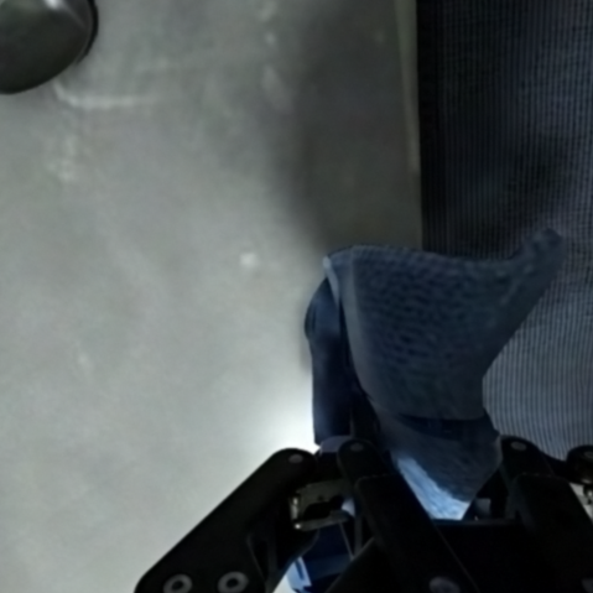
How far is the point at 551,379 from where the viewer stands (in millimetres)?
217

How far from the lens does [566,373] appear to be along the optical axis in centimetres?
21.5

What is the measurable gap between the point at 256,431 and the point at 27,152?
20.0cm

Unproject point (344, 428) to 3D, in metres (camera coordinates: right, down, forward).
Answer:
(0.021, 0.056, 0.156)

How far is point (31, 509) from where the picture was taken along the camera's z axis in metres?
0.271

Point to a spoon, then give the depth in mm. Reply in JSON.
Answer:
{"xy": [25, 60], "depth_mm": 227}

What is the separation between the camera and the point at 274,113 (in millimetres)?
224

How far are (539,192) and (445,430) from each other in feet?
0.560

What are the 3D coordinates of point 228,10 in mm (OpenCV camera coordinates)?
(-31, -136, 221)

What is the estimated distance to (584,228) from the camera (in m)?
0.207

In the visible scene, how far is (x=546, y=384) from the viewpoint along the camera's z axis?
217 millimetres

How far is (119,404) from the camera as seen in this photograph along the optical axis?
0.254m

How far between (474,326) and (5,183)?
10.38 inches

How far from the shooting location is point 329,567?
0.142 m

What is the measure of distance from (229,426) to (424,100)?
21.2 cm

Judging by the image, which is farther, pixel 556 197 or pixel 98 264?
pixel 98 264

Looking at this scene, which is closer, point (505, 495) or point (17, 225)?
point (505, 495)

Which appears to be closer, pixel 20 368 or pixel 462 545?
pixel 462 545
